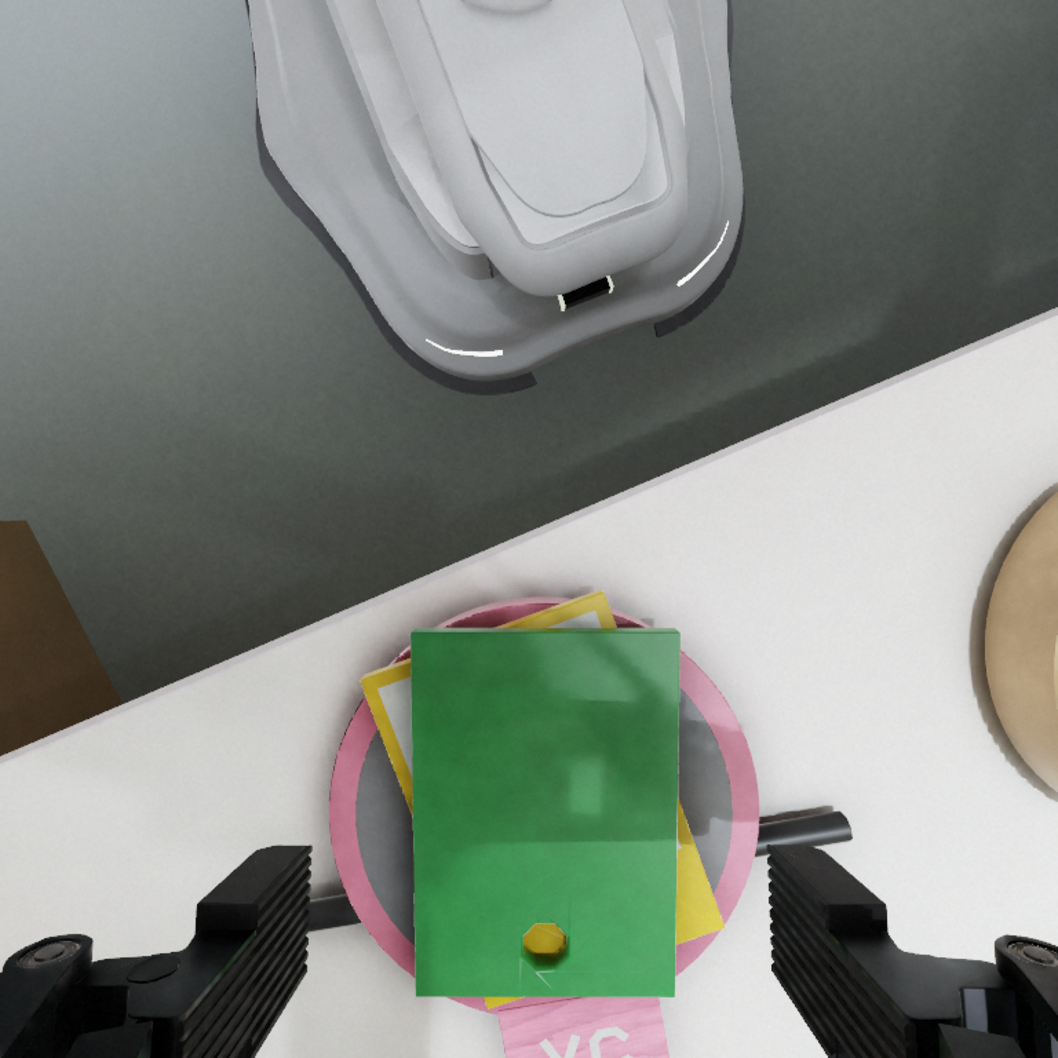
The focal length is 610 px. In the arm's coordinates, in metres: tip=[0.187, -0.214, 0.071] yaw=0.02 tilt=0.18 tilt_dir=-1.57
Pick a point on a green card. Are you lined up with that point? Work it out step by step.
Green card: pixel (510, 798)
Going straight down, the gripper lands at: (537, 800)
Gap right in the image ~ -0.006 m
Gap up in the image ~ 0.001 m
Image right, in the arm's axes = (cos(yaw), sin(yaw)) = (cos(0.02), sin(0.02)) = (1.000, 0.020)
Image up, in the arm's axes = (-sin(yaw), cos(yaw)) = (-0.020, 1.000)
Move = gap right * image right + gap up * image up = -0.006 * (1.000, 0.020) + 0.001 * (-0.020, 1.000) = (-0.006, 0.001) m
Goal = tip + move = (0.187, -0.214) + (-0.006, 0.001) = (0.181, -0.213) m
Length of the move = sqrt((-0.006)**2 + 0.001**2) = 0.006 m
Lined up (within 0.02 m)? 0.006 < 0.02, so yes
